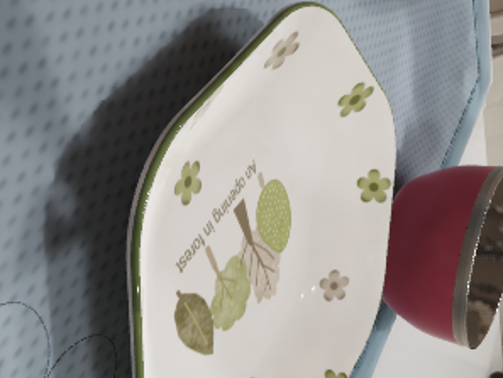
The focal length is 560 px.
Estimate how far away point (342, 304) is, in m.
0.295
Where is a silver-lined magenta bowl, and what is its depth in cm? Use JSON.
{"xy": [454, 205], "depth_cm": 33.1}
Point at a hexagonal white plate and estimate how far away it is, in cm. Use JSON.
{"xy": [273, 334], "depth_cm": 27.6}
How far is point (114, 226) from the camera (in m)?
0.188
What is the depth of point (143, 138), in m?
0.190
